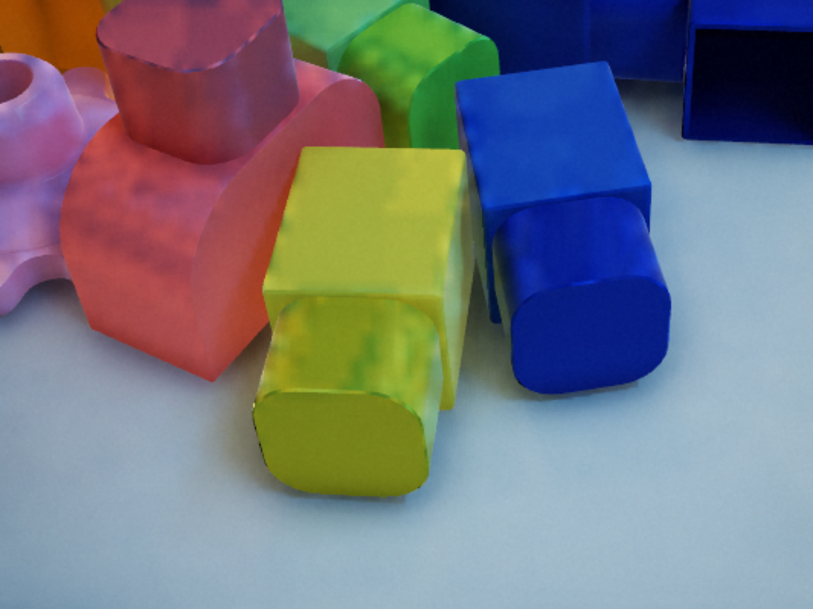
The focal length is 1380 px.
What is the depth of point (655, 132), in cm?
30.4
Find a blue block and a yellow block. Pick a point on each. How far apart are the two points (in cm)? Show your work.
Blue block: at (571, 248), depth ≈ 23.7 cm
Yellow block: at (379, 399), depth ≈ 21.8 cm
Gap across the image ≈ 4.0 cm
Depth gap = 23.7 - 21.8 = 1.9 cm
Straight-line distance = √(gap across the image² + depth gap²) = √(4.0² + 1.9²) = 4.4 cm
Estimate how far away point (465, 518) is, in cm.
23.6
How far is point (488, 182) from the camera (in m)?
0.248
